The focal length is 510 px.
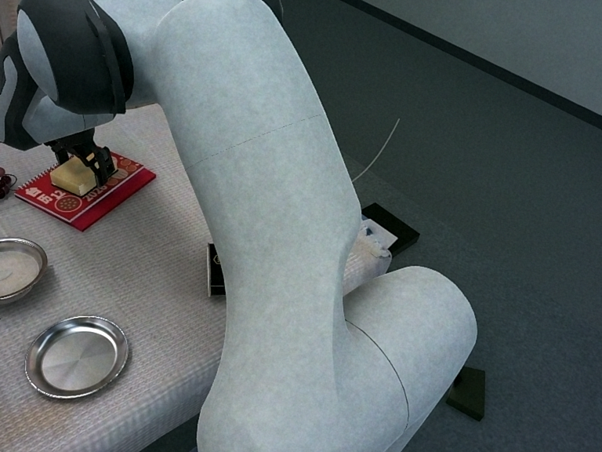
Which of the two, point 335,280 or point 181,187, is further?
point 181,187

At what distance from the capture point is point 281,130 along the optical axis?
32.1 centimetres

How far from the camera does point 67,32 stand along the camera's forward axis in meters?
0.344

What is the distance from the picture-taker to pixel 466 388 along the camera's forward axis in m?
1.644

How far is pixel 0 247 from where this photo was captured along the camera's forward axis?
82.9cm

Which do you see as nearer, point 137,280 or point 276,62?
point 276,62

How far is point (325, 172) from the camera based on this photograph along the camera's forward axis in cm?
33.5

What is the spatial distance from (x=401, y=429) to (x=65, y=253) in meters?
0.721

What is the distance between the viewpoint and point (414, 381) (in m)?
0.358

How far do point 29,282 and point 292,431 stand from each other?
0.652 metres

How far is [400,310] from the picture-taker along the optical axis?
381 mm

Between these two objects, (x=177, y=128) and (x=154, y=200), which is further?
(x=154, y=200)

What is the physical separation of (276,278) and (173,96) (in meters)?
0.136

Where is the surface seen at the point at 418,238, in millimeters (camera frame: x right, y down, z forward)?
(508, 53, 2192)

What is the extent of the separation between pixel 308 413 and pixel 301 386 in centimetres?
1.6

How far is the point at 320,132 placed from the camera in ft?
1.115

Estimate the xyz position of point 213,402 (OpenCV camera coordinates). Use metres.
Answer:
(-0.057, 0.115, 0.328)
